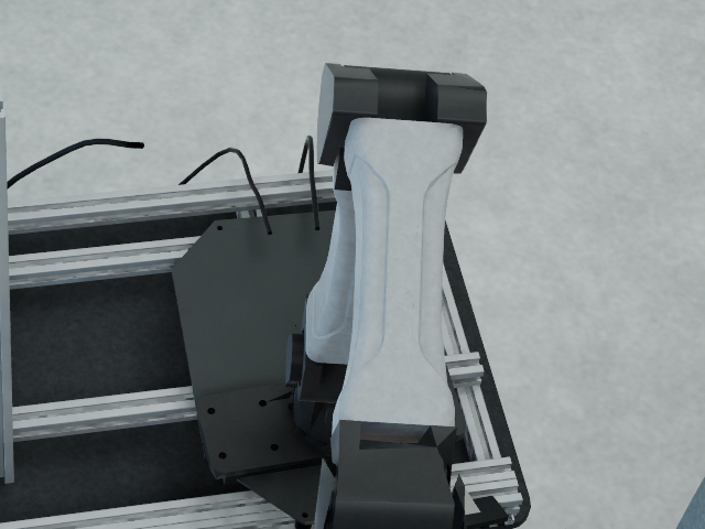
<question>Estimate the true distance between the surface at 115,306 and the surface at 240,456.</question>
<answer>0.7 feet</answer>
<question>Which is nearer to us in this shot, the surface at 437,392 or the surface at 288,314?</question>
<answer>the surface at 437,392</answer>
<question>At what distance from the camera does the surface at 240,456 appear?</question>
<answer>5.3 feet</answer>
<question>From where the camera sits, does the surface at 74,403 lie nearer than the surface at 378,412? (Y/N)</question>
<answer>N</answer>
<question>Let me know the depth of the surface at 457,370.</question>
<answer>5.6 feet</answer>
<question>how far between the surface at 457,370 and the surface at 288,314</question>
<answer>0.5 feet</answer>
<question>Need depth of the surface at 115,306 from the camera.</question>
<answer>5.8 feet</answer>
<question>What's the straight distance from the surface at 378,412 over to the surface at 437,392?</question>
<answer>0.1 feet</answer>
